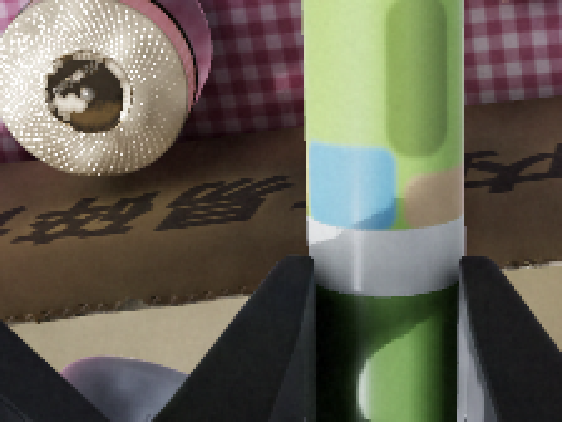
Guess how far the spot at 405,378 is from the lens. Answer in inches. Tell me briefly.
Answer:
Its depth is about 4.2 inches.
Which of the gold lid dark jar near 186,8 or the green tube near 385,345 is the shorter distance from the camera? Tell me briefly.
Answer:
The green tube is closest.
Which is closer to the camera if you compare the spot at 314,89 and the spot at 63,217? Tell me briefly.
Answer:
The closer one is the spot at 314,89.
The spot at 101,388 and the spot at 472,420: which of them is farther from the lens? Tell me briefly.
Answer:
The spot at 101,388.
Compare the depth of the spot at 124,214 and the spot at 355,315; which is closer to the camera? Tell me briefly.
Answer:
Looks like the spot at 355,315.
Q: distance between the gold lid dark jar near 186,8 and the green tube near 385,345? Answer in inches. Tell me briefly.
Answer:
Close to 9.8 inches.
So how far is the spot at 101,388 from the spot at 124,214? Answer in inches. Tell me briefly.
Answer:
About 4.4 inches apart.
